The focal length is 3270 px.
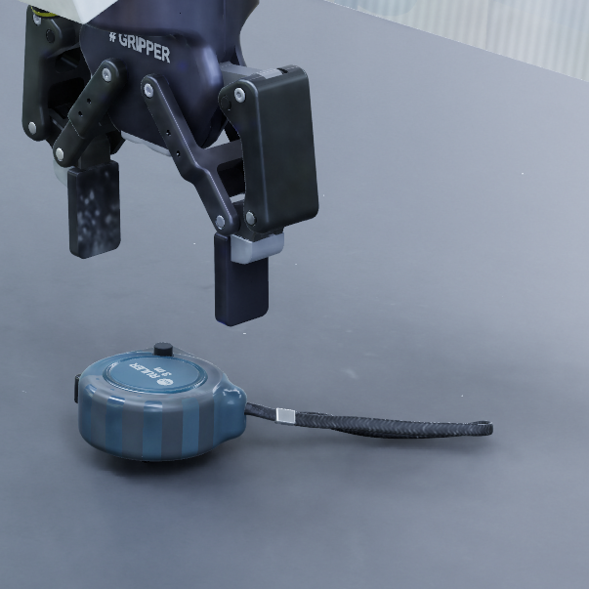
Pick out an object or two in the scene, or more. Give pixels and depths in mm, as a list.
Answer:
- dark blue tape measure (189,394): 1291 mm

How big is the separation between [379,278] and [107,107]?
0.251m

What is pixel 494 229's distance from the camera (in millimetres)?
1545

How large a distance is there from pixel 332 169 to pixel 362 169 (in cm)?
1.5

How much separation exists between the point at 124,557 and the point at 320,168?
0.433 metres

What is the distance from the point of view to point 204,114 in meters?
1.236

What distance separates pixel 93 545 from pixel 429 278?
0.300 m

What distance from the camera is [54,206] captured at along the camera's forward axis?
1583 millimetres

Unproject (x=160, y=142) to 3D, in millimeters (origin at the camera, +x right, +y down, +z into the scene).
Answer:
(-51, -59, 1257)

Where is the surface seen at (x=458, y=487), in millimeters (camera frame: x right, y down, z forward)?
(64, 76, 1285)

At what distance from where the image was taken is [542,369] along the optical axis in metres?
1.391

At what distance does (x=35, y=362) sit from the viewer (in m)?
1.406

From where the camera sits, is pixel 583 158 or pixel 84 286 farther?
pixel 583 158

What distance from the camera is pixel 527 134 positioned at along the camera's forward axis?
1669 mm

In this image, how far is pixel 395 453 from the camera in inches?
51.77

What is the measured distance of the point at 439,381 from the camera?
54.37 inches
